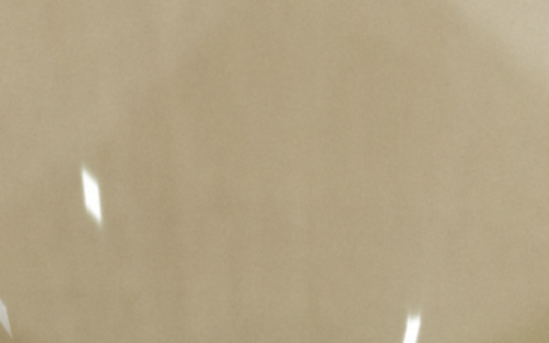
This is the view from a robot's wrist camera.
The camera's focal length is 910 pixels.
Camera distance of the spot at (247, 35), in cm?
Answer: 7.1
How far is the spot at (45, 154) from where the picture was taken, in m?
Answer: 0.074
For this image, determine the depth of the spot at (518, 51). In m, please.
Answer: 0.065
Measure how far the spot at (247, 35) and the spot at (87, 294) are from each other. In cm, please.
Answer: 2.8
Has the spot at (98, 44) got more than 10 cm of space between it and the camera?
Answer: nope
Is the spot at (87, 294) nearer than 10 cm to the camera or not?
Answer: yep
